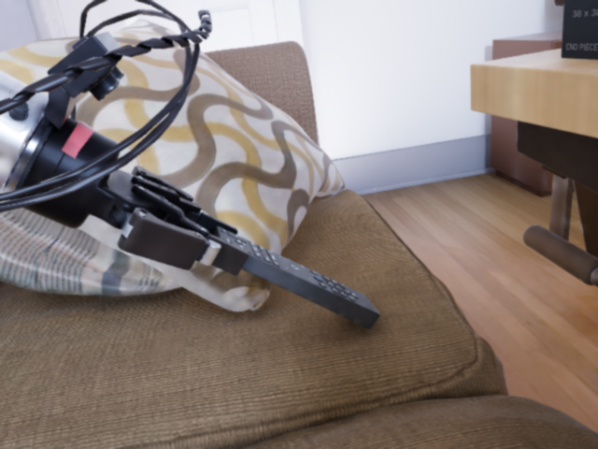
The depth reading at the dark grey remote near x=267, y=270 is 0.43 metres.
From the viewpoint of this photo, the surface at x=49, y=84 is 0.25 metres away.
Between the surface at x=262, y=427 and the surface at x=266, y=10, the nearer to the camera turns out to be the surface at x=262, y=427.
